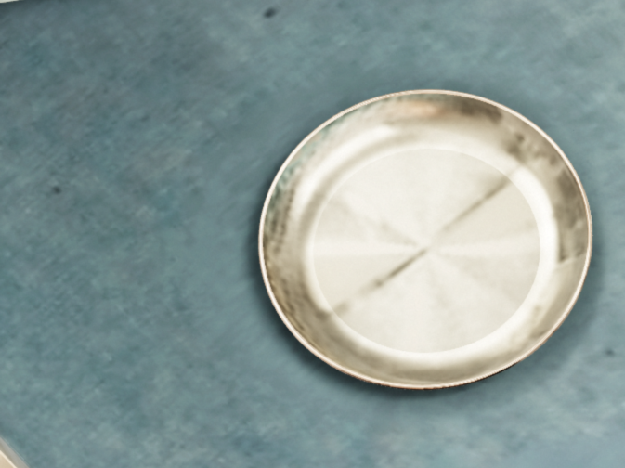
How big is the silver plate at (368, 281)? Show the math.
Physical size ≈ 13.8 cm
Opposite edges: (258, 239), (592, 239)
Size in the image = 592 - 258 = 334 px
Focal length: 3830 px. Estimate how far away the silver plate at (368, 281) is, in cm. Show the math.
Distance from the camera = focal length · physical size / size in the image = 3830 · 13.8 / 334 = 158.2 cm
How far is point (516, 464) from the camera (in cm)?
154.4
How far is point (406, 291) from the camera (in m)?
1.577
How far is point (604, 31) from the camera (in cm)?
162.7
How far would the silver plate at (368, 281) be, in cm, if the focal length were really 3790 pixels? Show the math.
Distance from the camera = focal length · physical size / size in the image = 3790 · 13.8 / 334 = 156.6 cm
